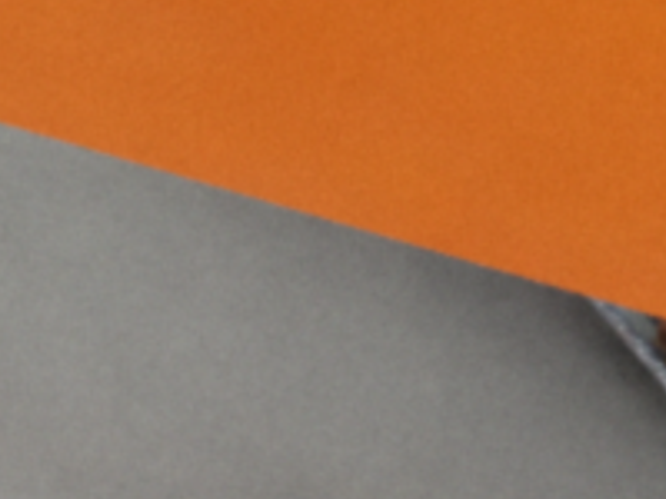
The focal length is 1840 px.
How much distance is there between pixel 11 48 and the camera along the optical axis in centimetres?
26.7

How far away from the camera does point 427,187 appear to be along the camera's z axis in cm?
25.5

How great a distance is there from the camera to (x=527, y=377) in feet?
1.383

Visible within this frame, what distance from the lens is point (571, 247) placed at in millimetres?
255

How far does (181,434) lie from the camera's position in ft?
1.429

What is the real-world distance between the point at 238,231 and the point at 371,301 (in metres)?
0.039

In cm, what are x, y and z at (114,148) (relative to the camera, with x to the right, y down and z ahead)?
(-3.5, -1.6, 29.2)

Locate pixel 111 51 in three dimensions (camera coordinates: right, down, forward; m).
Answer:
(-0.030, -0.027, 0.253)

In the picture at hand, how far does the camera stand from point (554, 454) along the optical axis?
414mm

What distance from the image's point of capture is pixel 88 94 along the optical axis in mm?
273

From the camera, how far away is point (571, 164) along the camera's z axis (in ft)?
0.749

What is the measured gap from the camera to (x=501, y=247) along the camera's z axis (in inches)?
10.49

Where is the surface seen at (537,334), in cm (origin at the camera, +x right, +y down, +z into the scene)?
(4.7, 2.0, 42.5)
